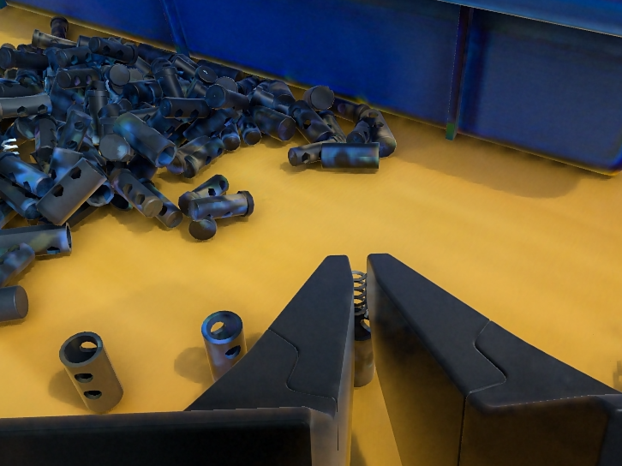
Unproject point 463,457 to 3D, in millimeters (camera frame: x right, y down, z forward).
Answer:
(16, 24, 61)

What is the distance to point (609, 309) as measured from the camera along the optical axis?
0.14 m

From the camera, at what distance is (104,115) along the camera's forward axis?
0.18 metres

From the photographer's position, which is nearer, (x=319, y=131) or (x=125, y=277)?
(x=125, y=277)

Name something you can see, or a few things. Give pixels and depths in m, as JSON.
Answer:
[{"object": "dark cylinder", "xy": [206, 231], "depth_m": 0.157}, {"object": "dark grey sleeve", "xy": [2, 309], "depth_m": 0.136}]

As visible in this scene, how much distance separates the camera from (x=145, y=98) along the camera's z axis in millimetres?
199

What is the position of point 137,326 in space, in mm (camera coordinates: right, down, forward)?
(-43, 23, 140)

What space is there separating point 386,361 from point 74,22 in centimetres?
24.1

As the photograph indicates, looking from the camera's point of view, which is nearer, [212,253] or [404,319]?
[404,319]

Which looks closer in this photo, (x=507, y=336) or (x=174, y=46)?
(x=507, y=336)

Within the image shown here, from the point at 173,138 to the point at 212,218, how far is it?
0.04m

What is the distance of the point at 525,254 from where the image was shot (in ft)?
0.50

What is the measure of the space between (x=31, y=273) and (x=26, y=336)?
2.1 cm

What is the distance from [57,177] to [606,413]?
0.494 feet

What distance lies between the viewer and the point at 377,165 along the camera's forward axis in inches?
6.94

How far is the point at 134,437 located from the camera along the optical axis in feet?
0.12

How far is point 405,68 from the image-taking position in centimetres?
18.3

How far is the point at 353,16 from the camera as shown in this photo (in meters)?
0.18
